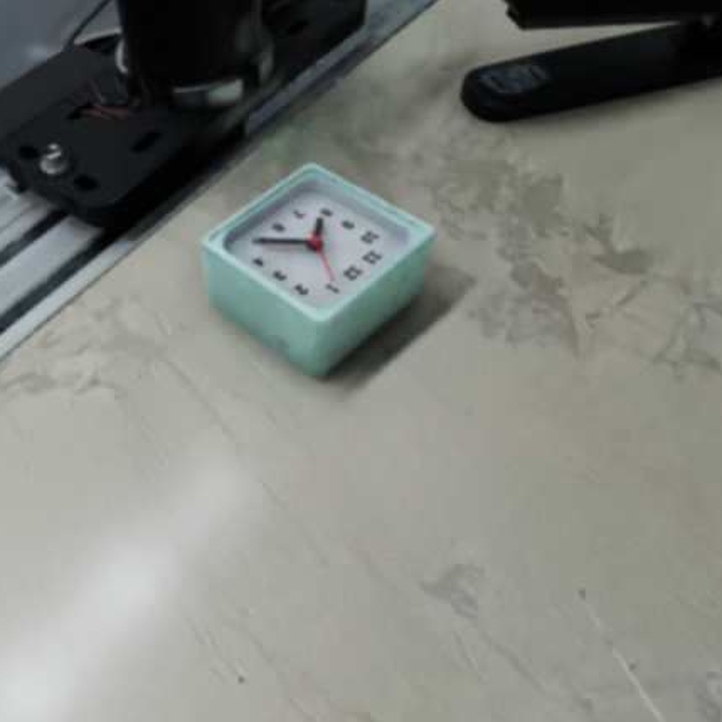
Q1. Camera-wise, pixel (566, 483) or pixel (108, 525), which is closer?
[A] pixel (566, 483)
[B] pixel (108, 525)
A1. [B] pixel (108, 525)

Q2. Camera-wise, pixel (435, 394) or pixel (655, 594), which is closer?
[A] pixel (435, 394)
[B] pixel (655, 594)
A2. [B] pixel (655, 594)

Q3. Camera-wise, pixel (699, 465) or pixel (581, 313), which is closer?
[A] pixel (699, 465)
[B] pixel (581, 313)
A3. [A] pixel (699, 465)

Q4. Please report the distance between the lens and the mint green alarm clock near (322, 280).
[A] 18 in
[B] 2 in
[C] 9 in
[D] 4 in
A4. [C] 9 in

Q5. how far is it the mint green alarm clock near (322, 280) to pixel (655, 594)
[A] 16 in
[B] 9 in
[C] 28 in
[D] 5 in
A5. [D] 5 in

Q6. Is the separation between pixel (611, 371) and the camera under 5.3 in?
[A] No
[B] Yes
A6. [A] No

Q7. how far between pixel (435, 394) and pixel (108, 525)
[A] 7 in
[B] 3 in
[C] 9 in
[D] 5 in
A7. [D] 5 in

